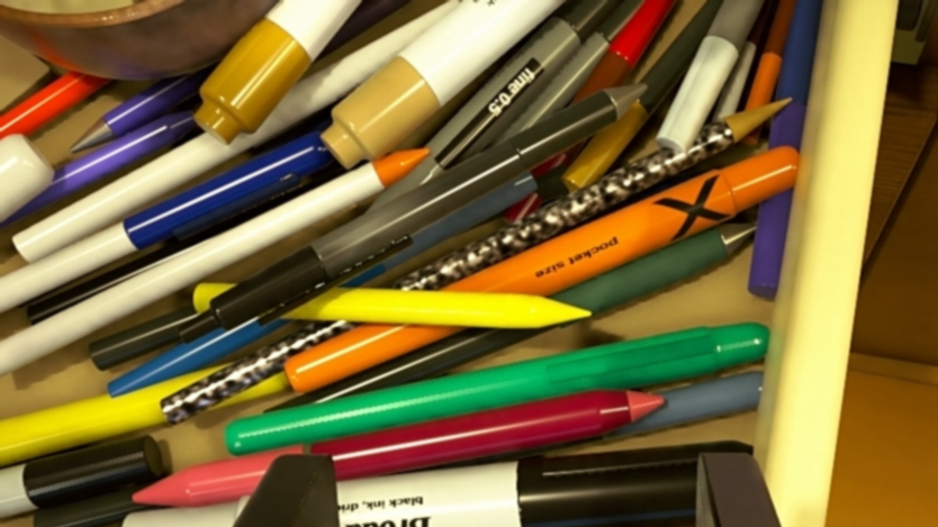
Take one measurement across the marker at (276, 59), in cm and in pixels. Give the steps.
Physical size: about 1.6 cm
Opposite edges: (245, 34), (298, 78)
Size in the image = sqrt((298 - 245)^2 + (78 - 34)^2) = 69 px
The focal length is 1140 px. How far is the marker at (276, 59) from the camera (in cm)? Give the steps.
Depth = focal length * physical size / size in the image = 1140 * 1.6 / 69 = 26.4 cm
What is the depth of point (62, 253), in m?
0.288
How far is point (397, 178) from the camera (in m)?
0.285
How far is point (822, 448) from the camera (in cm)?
20.4
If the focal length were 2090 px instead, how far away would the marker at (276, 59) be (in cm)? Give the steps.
Depth = focal length * physical size / size in the image = 2090 * 1.6 / 69 = 48.5 cm
